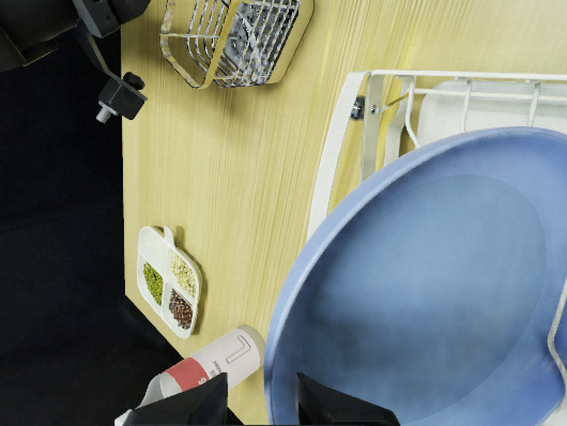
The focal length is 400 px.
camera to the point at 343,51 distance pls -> 35.6 centimetres
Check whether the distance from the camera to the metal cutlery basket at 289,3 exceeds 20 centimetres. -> Yes
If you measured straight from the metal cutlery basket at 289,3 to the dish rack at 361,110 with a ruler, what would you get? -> 13.4 centimetres
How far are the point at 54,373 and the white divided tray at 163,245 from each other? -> 34.2 centimetres
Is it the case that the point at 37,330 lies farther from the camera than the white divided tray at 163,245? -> Yes
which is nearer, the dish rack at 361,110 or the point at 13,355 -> The dish rack at 361,110
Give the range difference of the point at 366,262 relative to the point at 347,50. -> -15.3 centimetres
